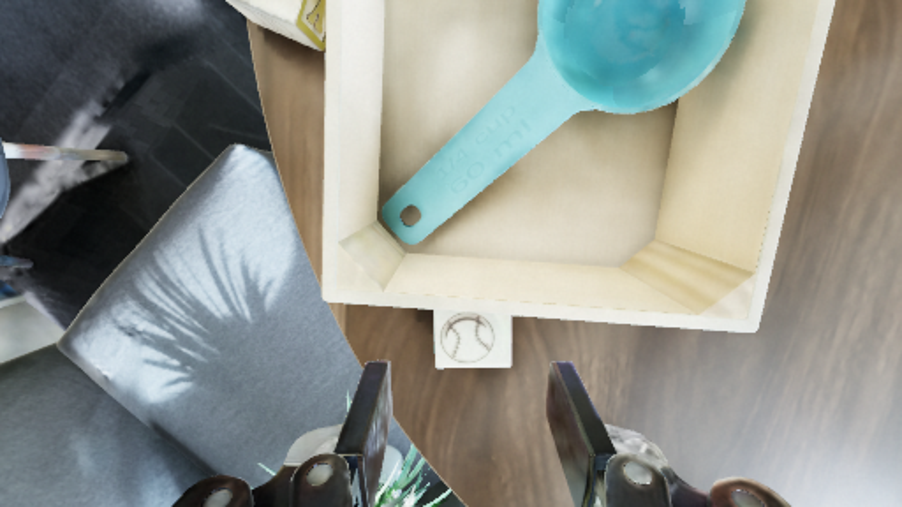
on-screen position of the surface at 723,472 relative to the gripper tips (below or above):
below
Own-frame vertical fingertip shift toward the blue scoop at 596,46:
up
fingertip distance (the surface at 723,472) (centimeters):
16.3
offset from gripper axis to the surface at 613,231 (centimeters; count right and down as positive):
+6.6, -3.6
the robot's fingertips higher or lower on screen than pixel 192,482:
higher
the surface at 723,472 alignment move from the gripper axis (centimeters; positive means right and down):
+13.3, +8.7
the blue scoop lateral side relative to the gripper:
right
